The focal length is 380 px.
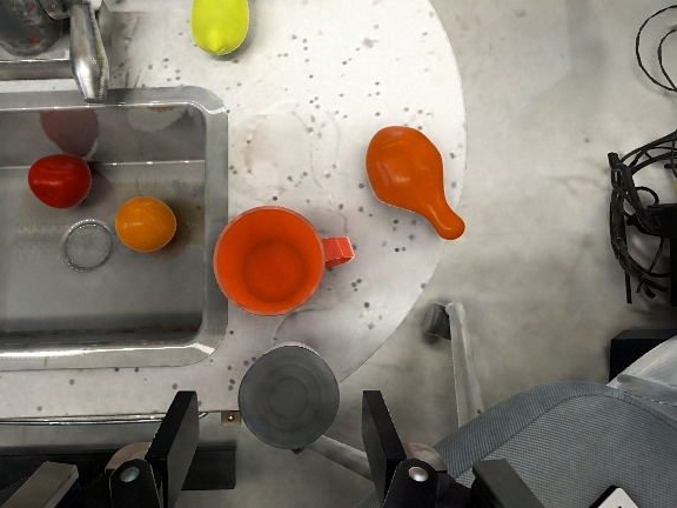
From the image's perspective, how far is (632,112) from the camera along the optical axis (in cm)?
95.7

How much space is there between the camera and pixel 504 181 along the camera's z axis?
888 mm

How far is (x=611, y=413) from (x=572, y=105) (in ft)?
2.71

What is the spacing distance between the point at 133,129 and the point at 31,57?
0.07 metres

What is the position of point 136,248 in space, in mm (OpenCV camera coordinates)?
(-151, -4, 265)

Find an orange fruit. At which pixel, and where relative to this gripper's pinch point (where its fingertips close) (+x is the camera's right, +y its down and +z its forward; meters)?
(158, 221), offset (-0.108, -0.083, 0.107)

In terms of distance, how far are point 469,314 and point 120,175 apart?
2.344 feet

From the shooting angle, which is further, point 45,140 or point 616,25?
point 616,25

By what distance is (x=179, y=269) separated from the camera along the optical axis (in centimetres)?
29.1

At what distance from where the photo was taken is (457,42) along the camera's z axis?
0.95 meters

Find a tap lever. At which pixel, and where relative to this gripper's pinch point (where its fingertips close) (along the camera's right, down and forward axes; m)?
(95, 71), offset (-0.123, -0.170, 0.058)

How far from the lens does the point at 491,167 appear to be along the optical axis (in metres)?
0.89

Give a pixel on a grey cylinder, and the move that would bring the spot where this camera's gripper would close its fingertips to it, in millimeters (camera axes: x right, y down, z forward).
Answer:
(275, 390), offset (-3, 0, 7)

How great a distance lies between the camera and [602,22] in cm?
100.0

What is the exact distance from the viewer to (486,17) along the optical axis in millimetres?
972

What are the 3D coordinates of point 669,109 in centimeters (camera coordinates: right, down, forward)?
(75.1, -33.1, 96.7)

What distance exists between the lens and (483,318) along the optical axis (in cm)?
82.1

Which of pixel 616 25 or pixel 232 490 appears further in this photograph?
pixel 616 25

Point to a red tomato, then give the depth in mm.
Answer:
(52,179), 254 mm

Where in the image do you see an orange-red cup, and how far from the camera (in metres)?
[274, 252], 0.231 metres

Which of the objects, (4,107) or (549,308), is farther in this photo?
(549,308)

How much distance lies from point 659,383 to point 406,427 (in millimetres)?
543
